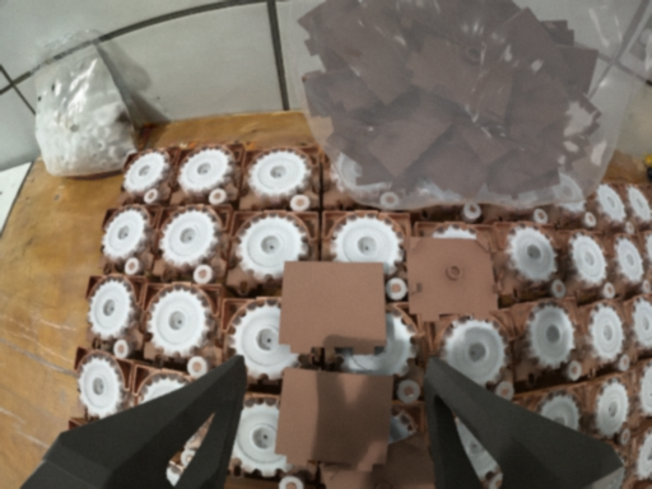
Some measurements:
**Compute the depth of the brown cover located at (x=330, y=311) in camera coordinates. Use centimeters. Tell me briefly.**
16.1 centimeters, roughly.

**Compute the depth of point (x=199, y=297) in camera coordinates. Use centimeters. Tell me briefly.**
17.8 centimeters, roughly.

**Compute the depth of point (x=167, y=343) in camera coordinates. Use centimeters. Tell me briefly.**
16.2 centimeters, roughly.

